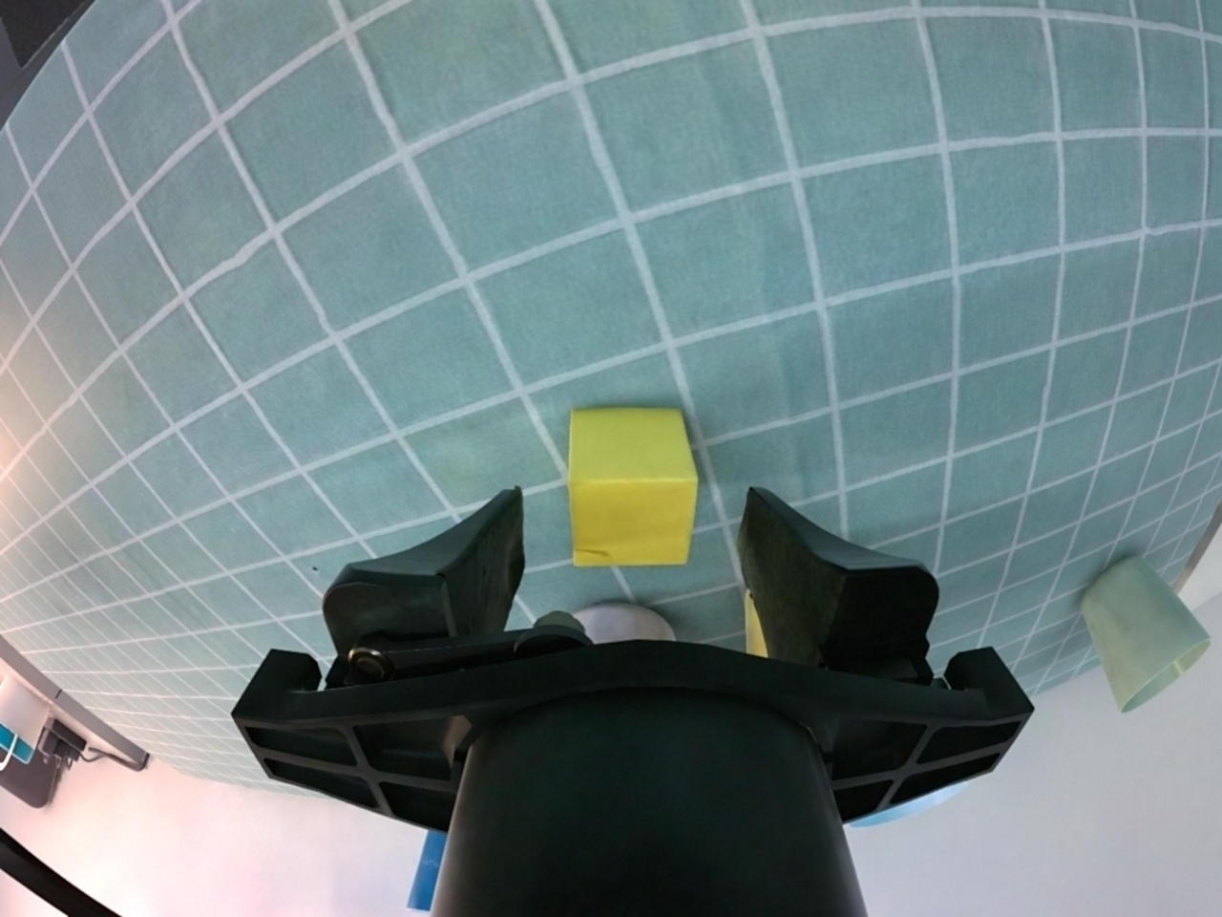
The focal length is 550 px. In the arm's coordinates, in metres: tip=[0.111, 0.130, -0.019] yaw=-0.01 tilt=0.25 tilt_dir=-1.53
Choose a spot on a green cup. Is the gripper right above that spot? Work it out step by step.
Green cup: pixel (1127, 595)
Going straight down, the gripper lands at: (624, 458)
Error right in the picture ≈ 0.303 m
Error up in the picture ≈ -0.085 m
Picture right, in the arm's axes = (cos(yaw), sin(yaw)) = (cos(-0.01), sin(-0.01)) = (1.000, -0.010)
Picture up, in the arm's axes = (-sin(yaw), cos(yaw)) = (0.010, 1.000)
Move = error right * picture right + error up * picture up = 0.303 * (1.000, -0.010) + (-0.085) * (0.010, 1.000) = (0.302, -0.088) m
Target = tip + move = (0.111, 0.130) + (0.302, -0.088) = (0.413, 0.042) m
Length of the move = sqrt(0.302^2 + (-0.088)^2) = 0.315 m
Lined up (within 0.02 m)? 0.315 >= 0.02, so no
